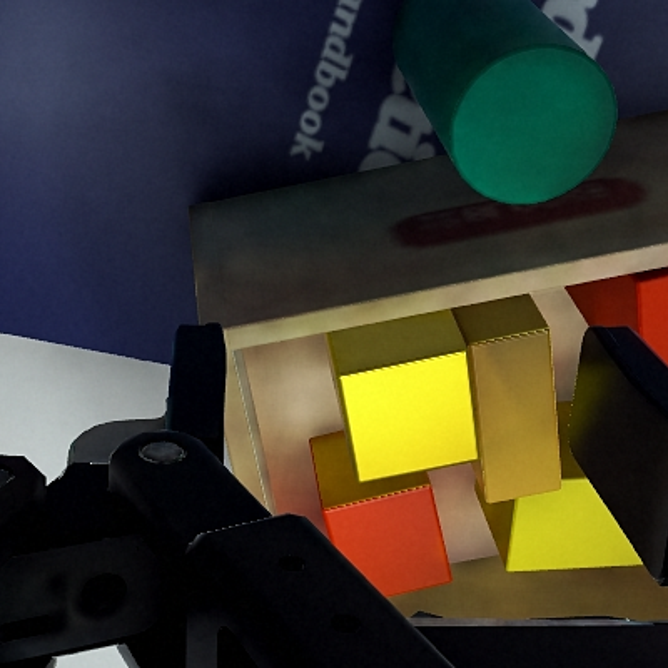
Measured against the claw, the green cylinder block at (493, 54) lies right.
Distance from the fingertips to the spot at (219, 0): 106 millimetres.
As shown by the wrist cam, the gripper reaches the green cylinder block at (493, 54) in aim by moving up.
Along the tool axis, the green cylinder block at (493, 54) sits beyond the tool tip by 38 millimetres.
